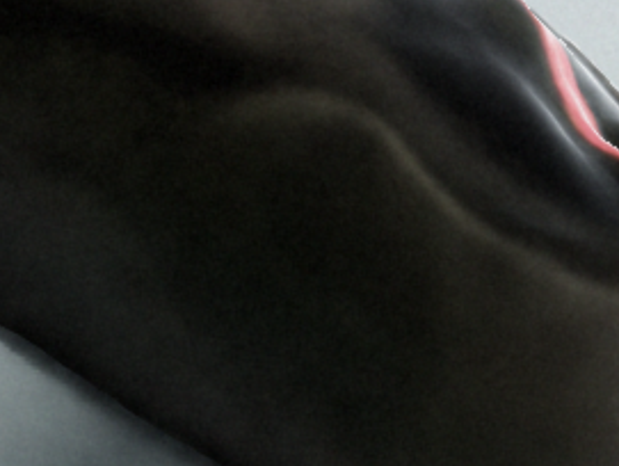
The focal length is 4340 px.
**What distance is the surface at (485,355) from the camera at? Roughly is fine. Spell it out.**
Fifty-four centimetres

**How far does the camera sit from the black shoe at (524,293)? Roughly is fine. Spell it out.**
Fifty-four centimetres

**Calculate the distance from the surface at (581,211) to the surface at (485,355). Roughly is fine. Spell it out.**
Three centimetres

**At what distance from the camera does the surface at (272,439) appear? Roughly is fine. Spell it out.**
Fifty-five centimetres

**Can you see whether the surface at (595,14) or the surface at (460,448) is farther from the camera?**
The surface at (595,14)

